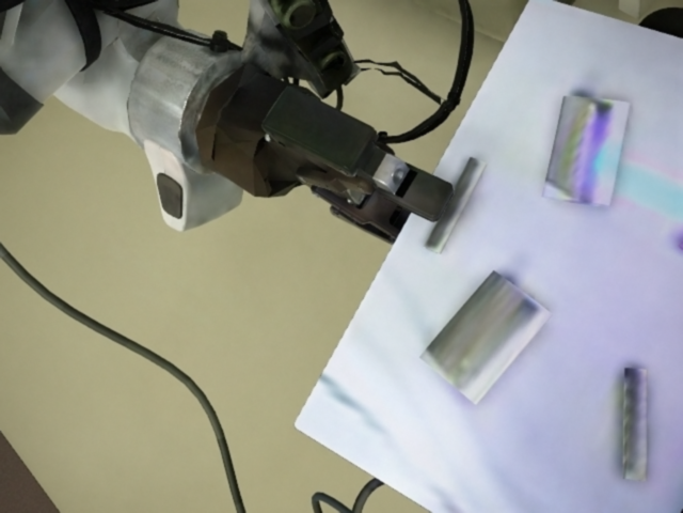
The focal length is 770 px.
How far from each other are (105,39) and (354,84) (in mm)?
970

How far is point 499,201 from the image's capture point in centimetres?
43.8

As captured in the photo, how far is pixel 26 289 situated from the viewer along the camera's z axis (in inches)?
58.73

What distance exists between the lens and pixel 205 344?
4.385 feet

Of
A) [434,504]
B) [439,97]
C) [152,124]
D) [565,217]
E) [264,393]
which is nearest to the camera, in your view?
[434,504]

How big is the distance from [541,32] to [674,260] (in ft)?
0.523

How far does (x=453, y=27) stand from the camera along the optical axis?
1.381 meters

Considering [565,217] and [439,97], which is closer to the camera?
[565,217]

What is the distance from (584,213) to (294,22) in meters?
0.212

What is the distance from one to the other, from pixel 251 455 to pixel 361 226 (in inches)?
32.30

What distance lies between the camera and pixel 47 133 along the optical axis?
1.599 m

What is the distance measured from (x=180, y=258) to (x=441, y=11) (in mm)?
635

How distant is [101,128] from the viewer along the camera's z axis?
5.111 ft

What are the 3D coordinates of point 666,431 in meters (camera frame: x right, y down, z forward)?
(0.160, 0.086, 0.378)

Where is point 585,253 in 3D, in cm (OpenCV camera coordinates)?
(13.2, -0.1, 41.5)

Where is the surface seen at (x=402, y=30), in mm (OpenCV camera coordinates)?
(113, -415, 1411)

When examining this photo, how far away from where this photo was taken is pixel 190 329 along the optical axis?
4.444 ft

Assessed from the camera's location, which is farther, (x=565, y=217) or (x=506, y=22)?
(x=506, y=22)

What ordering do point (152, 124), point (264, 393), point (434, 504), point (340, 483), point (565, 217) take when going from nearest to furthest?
point (434, 504)
point (565, 217)
point (152, 124)
point (340, 483)
point (264, 393)

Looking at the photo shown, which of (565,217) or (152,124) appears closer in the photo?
(565,217)

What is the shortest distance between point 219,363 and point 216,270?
0.169 meters

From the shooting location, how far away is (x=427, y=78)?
1.365 meters

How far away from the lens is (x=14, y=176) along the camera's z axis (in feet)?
5.215
